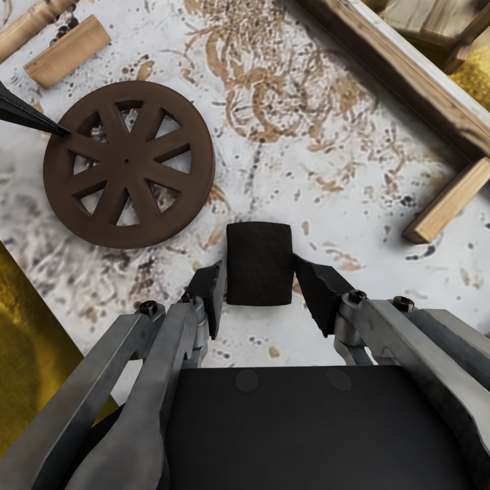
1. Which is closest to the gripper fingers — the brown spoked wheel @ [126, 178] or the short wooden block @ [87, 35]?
The brown spoked wheel
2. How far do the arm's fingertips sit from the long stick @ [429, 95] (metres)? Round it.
About 0.16 metres
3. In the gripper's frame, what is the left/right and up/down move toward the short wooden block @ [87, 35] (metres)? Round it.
0.13 metres to the left; 0.16 metres up
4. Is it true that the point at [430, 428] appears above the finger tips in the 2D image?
No
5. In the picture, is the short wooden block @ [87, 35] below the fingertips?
No
